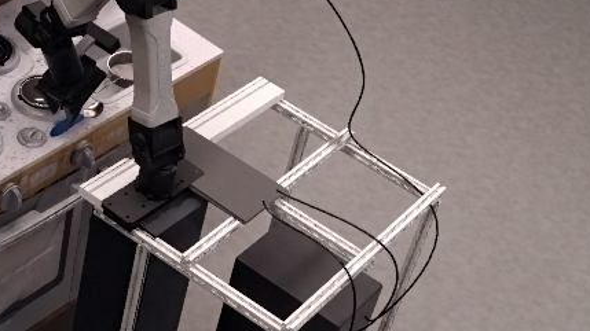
What's the distance to the oven door at pixel (25, 242) from the camera position, in m?
2.65 m
What's the extra depth of point (237, 84) beyond point (99, 19), in m?
0.95 m
Figure out whether point (436, 52) or point (14, 225) is nearer the camera.
point (14, 225)
how far between point (14, 225) and point (237, 84)
(Unit: m)
1.36 m
Would you say point (248, 236) lies more than 5 m from where the camera is?
no
quick q: point (314, 4) farther from cam than point (405, 320)?
yes
How far from the oven door at pixel (25, 242) is point (436, 52), in m?
1.82 m
